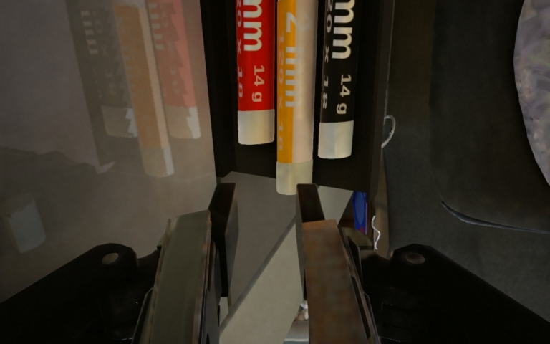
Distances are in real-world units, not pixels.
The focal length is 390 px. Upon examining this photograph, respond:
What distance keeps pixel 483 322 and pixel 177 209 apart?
127 millimetres

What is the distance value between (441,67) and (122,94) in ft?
0.85

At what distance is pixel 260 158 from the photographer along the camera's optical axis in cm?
20.6

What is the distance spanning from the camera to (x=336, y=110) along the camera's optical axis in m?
0.16

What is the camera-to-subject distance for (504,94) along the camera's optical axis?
0.28m

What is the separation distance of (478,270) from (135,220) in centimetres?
118.3

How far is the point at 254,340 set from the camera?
28.4cm

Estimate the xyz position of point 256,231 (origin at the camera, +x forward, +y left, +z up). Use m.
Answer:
(0.260, 0.012, -0.039)

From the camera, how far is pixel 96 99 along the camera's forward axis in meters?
0.12

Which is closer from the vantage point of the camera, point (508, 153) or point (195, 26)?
point (195, 26)

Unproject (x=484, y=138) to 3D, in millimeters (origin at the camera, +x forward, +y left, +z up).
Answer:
(293, -158, 25)

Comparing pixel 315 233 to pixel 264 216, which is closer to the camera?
pixel 315 233

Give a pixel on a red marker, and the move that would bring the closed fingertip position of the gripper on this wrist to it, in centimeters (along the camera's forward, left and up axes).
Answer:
(256, 51), offset (2.3, 0.6, 6.5)

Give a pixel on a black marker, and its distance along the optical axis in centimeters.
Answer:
(337, 129), 16.4 centimeters

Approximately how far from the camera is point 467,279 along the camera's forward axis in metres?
0.09

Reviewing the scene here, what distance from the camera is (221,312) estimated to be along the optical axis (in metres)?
0.22

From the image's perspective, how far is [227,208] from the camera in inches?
4.77

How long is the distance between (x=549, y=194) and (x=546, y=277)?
968mm

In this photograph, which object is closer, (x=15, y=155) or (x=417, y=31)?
(x=15, y=155)

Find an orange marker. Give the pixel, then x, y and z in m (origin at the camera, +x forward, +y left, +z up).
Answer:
(299, 103), at (0.169, -0.011, 0.030)
